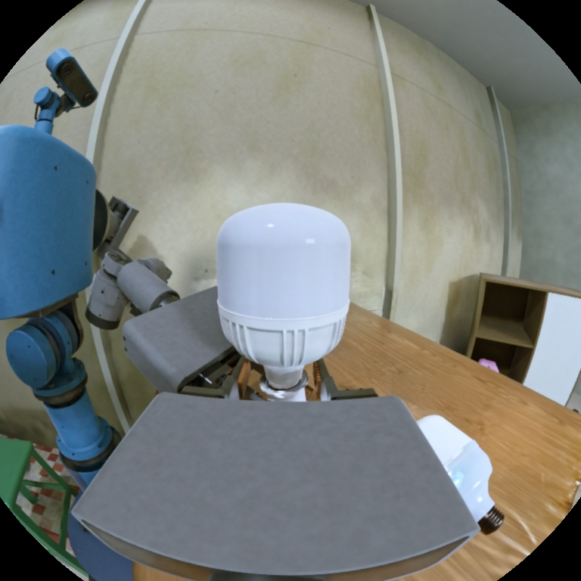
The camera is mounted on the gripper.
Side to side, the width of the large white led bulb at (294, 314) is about 0.084 meters.
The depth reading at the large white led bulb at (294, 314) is 0.135 meters.
